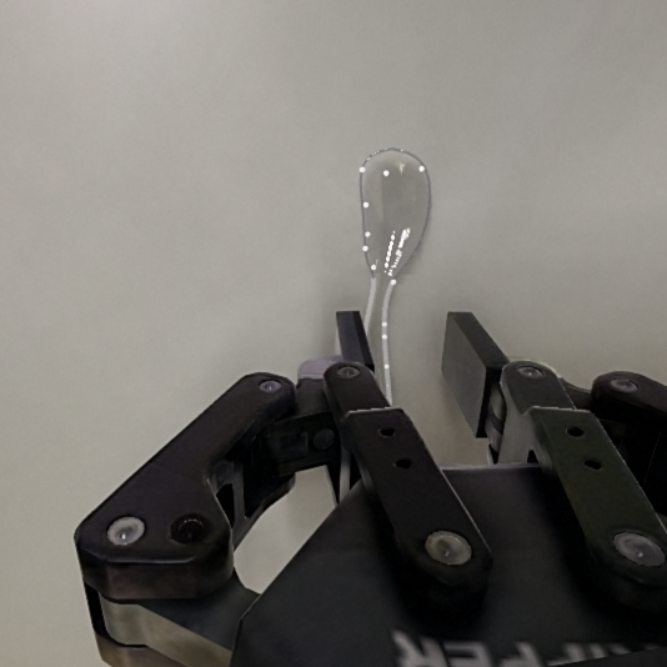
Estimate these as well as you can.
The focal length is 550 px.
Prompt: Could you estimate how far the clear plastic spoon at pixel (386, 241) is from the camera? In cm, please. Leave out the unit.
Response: 18.3

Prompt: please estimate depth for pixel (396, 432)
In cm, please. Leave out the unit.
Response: 10.0

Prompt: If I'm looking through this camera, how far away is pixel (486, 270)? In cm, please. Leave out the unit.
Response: 19.3

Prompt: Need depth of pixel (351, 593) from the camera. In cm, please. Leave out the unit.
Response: 7.7

